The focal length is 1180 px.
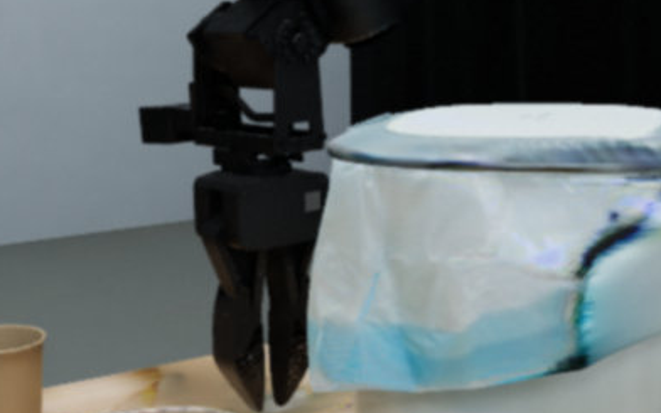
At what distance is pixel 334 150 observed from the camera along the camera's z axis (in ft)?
2.055

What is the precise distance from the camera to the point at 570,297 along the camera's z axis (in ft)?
1.793

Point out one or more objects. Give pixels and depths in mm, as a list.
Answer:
- white container (516, 273): 549 mm

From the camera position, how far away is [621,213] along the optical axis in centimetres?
55.1

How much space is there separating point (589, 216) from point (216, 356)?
356 mm

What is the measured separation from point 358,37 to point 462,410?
32.4 centimetres

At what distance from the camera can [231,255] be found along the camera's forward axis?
2.658 feet

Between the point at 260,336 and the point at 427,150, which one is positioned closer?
the point at 427,150

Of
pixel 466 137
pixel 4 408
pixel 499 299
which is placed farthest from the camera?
pixel 4 408

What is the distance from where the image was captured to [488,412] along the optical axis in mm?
605

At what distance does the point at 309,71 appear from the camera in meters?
0.785

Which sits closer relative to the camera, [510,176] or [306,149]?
[510,176]

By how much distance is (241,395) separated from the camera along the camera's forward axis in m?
0.841

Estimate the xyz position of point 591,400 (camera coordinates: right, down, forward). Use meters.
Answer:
(0.130, 0.097, 0.590)

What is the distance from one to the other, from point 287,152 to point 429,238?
0.218 metres

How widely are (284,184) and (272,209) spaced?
0.063ft

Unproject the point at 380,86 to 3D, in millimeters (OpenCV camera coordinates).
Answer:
(91, -220, 2181)

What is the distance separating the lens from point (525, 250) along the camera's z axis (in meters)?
0.551
